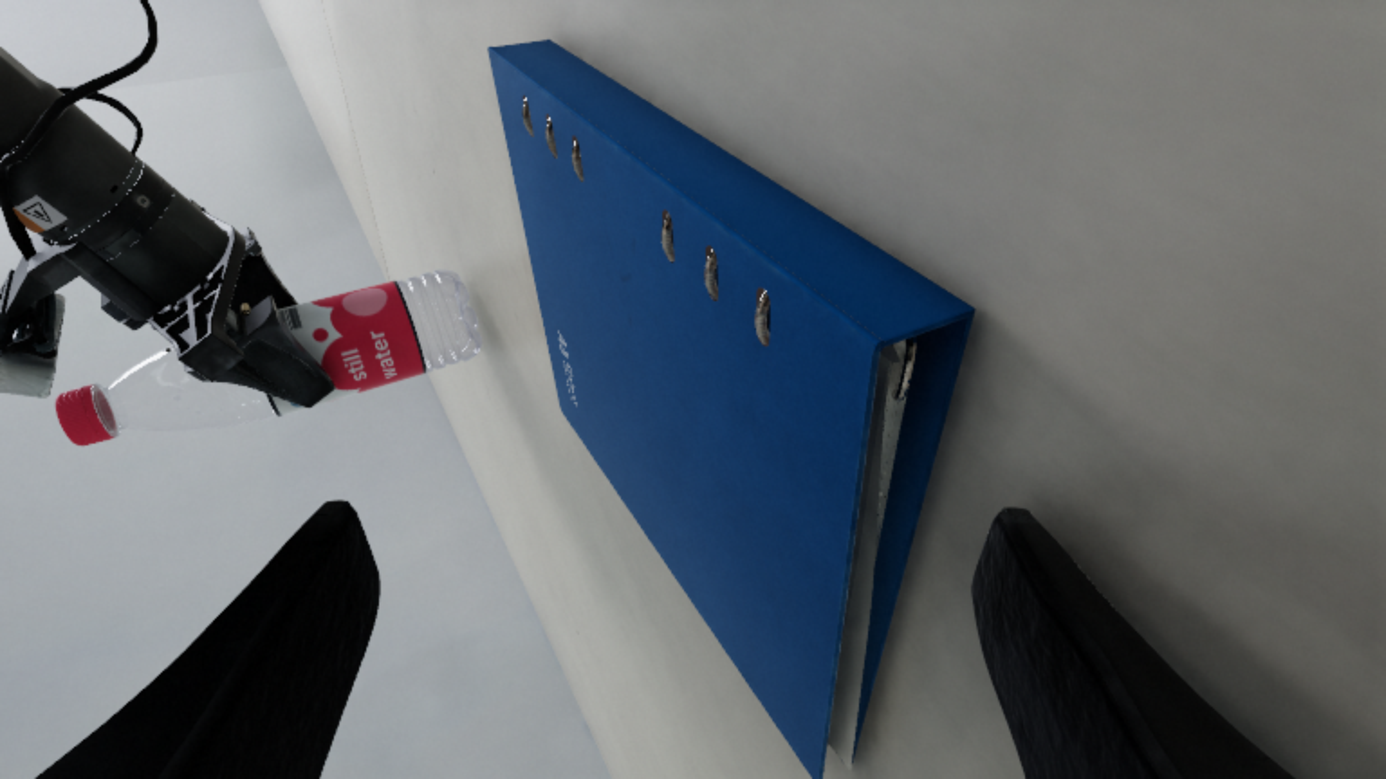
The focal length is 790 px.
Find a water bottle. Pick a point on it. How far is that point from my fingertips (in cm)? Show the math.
Where the fingertips would meet: at (678, 544), depth ≈ 13.0 cm
Water bottle: at (390, 339), depth ≈ 47.6 cm
Forward = object depth - fingertip depth = 47.6 - 13.0 = 34.6 cm
Right of the fingertips ≈ -18.0 cm
Down from the fingertips ≈ -5.6 cm
Straight-line distance = √(forward² + right² + down²) = √(34.6² + (-18.0)² + (-5.6)²) = 39.4 cm
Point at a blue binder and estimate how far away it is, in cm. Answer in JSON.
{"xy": [813, 354], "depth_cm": 13.8}
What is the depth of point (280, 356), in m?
0.44
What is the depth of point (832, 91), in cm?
14.5
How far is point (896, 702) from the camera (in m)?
0.19
